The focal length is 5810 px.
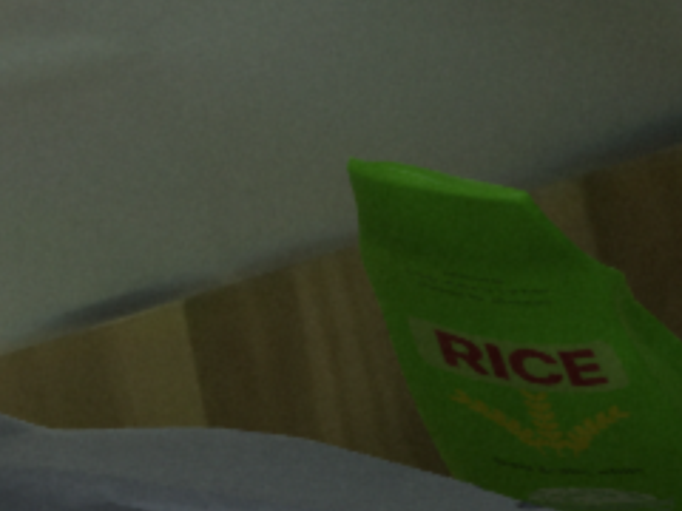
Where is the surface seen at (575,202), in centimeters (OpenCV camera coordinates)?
(7.8, -1.7, 193.2)

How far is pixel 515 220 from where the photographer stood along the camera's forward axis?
1645 millimetres

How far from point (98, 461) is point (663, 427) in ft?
1.121

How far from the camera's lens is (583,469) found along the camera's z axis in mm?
1763

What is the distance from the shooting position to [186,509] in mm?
1399

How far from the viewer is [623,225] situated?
192.2cm

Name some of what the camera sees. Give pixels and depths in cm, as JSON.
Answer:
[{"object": "green rice bag", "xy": [606, 381], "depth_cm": 171.1}]

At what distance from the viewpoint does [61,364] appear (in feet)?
6.393

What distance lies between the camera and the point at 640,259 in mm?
1912

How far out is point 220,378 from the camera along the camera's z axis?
1.929 meters

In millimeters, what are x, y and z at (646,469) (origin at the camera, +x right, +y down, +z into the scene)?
(93, 65, 1759)

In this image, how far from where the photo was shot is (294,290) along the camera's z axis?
1.941 metres
